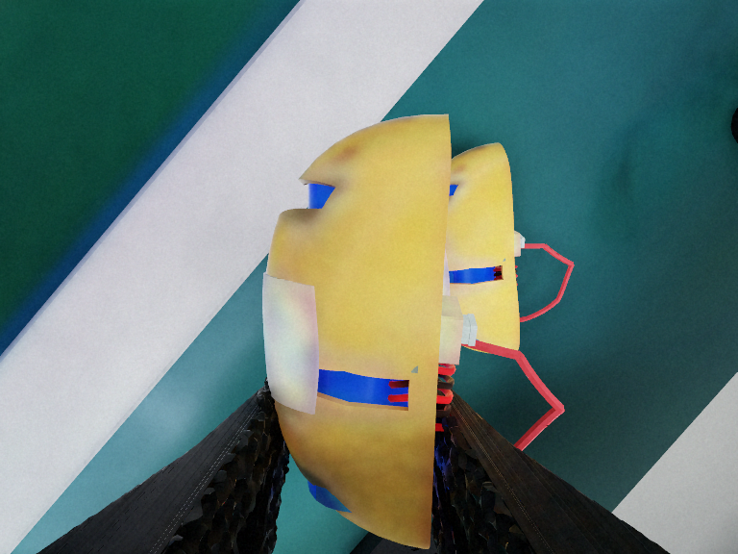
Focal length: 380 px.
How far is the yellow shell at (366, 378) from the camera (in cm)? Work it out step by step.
Physical size ≈ 7.9 cm
Endpoints: (350, 134), (377, 535)
Apparent size = √((377 − 350)² + (535 − 134)²) = 402 px
Distance = focal length × physical size / apparent size = 380 × 7.9 / 402 = 7.5 cm
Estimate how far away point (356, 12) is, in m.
0.143
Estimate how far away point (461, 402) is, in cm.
7.9
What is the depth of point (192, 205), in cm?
14.5
